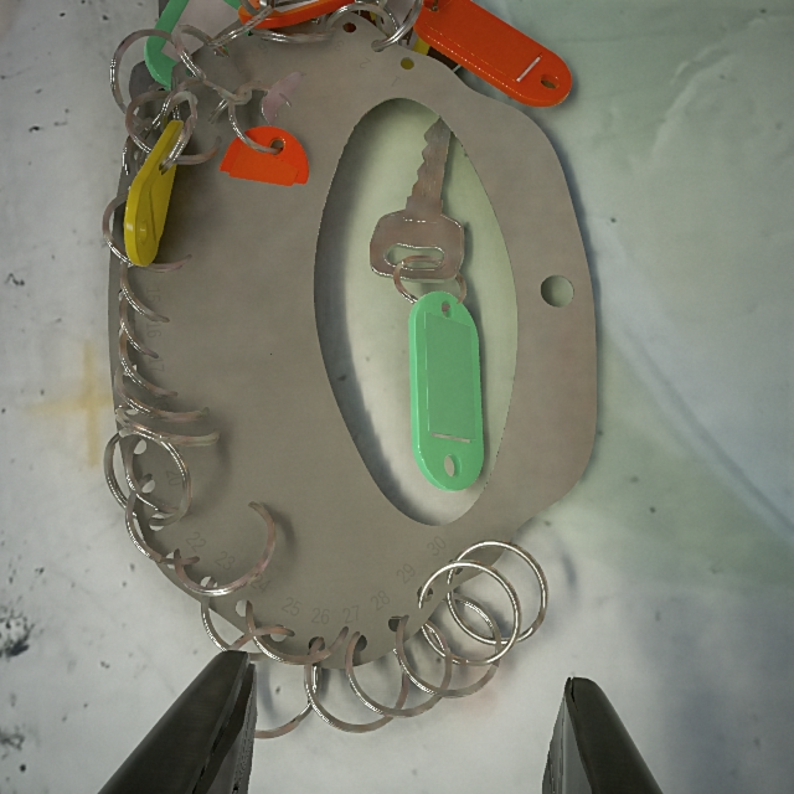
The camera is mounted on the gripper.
Input: Is the closest approach of the TCP's axis to pixel [730, 536] within 0.042 metres? (Y/N)
Output: N
Input: How far does the hand need to go straight ahead to be even with the silver metal key holder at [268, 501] in m? Leave out the unit.
Output: 0.09
Input: How far forward of the tool tip is pixel [792, 484], along the tool axis in m? Leave out the unit.
Output: 0.11
